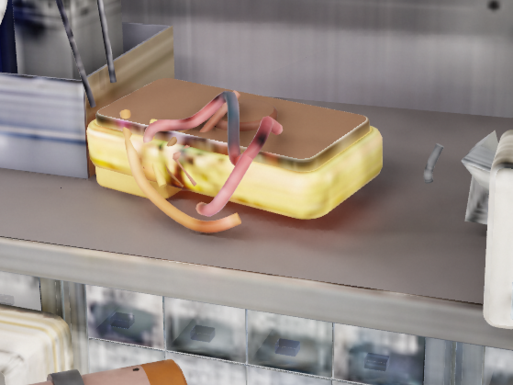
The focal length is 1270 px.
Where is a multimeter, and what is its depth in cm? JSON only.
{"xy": [318, 175], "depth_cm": 72.1}
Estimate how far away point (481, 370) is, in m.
0.814
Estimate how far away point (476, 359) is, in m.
0.812
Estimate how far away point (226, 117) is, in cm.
77.6
